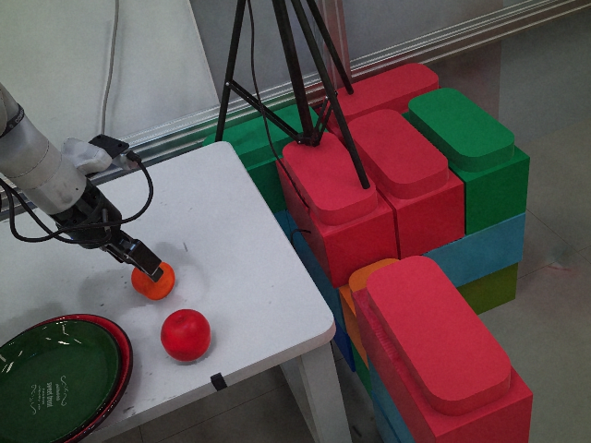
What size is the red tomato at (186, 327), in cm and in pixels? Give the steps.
Real size ≈ 7.5 cm
Opposite edges: (186, 309), (186, 361)
Size in pixels = 361 - 309 = 52 px
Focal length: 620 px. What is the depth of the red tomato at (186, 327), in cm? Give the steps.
Depth = focal length * real size / size in pixels = 620 * 7.5 / 52 = 89.4 cm
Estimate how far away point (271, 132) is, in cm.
145.0
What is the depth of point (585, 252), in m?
1.649
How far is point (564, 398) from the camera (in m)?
1.354
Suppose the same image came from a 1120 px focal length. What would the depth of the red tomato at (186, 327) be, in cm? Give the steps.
Depth = focal length * real size / size in pixels = 1120 * 7.5 / 52 = 161.5 cm
